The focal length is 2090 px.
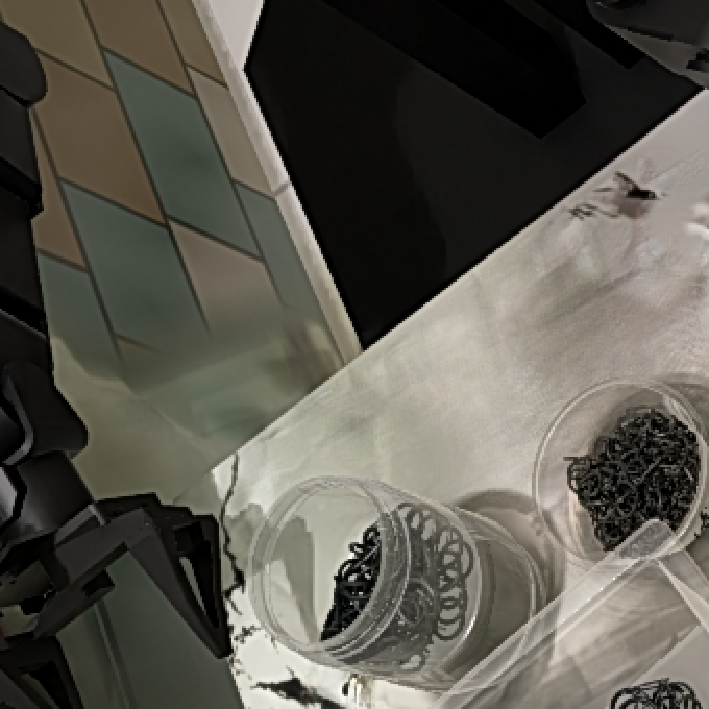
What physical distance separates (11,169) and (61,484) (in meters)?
0.243

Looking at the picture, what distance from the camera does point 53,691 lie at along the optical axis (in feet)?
3.803

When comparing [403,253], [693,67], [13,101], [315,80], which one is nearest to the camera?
[693,67]

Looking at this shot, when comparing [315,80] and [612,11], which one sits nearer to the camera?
[612,11]

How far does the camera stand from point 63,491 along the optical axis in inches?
44.28

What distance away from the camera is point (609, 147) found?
170.1cm

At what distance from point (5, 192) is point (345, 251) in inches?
23.77

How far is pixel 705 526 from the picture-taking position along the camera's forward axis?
103.6cm

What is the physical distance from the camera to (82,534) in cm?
109.8

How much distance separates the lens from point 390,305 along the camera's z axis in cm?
179.8

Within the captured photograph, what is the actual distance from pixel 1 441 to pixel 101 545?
0.285ft

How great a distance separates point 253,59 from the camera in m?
1.977

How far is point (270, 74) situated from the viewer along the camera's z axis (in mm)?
1958

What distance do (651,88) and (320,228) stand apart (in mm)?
341

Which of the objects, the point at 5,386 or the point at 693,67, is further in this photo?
the point at 5,386

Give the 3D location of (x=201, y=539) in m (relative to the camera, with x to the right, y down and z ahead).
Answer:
(-0.082, 0.098, 1.117)

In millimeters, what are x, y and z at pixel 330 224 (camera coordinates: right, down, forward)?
(-21, -116, 1864)
